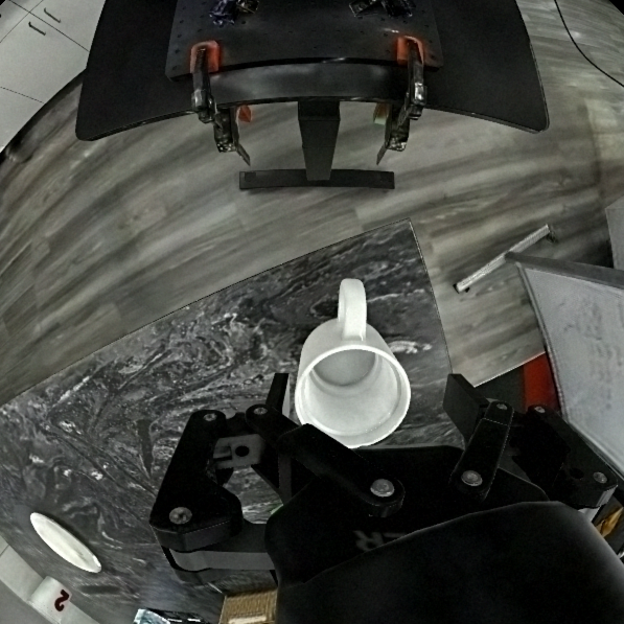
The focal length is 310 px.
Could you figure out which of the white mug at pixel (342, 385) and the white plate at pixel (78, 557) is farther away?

the white plate

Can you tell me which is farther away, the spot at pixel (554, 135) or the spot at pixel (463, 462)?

the spot at pixel (554, 135)

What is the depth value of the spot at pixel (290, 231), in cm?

124.8 cm

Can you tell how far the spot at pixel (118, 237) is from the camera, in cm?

124.7 cm

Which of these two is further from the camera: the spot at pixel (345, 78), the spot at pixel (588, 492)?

the spot at pixel (345, 78)

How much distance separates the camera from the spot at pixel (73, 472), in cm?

38.7 cm

